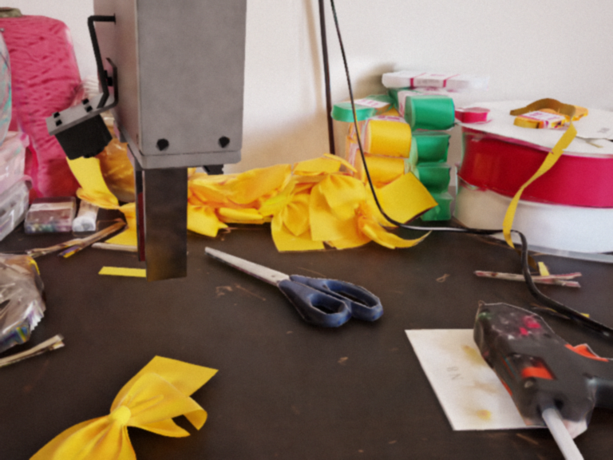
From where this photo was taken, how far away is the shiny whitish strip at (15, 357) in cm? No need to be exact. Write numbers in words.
Thirty-five centimetres.
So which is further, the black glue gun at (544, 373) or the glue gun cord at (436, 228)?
The glue gun cord.
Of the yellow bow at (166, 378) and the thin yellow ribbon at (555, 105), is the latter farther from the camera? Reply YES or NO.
YES.
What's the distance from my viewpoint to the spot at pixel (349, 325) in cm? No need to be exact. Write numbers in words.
Forty-one centimetres.
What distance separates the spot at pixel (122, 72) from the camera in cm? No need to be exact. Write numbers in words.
Twenty-nine centimetres.
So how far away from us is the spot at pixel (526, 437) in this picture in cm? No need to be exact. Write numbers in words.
Thirty-two centimetres.
